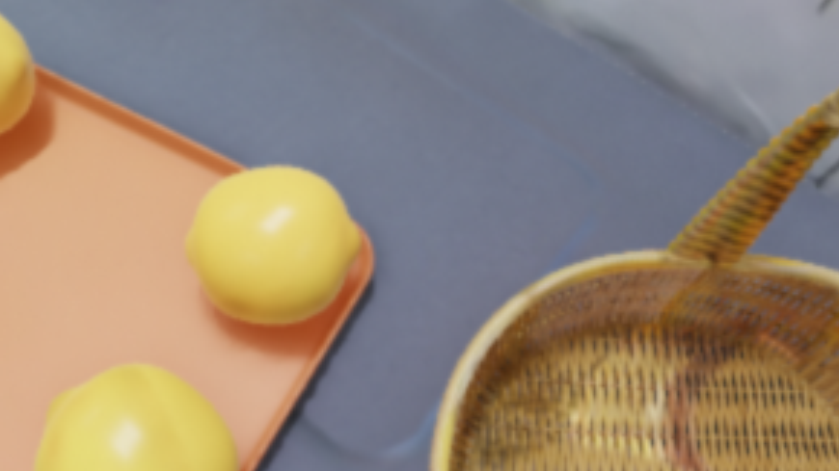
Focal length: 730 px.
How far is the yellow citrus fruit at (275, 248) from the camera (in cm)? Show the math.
Real size ≈ 7.6 cm
Endpoints: (234, 174), (312, 316)
Apparent size = √((312 − 234)² + (316 − 174)²) = 162 px
Distance from the camera = focal length × real size / apparent size = 730 × 7.6 / 162 = 34.2 cm
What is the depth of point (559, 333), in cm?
39.4
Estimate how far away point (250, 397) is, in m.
0.371
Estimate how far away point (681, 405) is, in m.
0.383
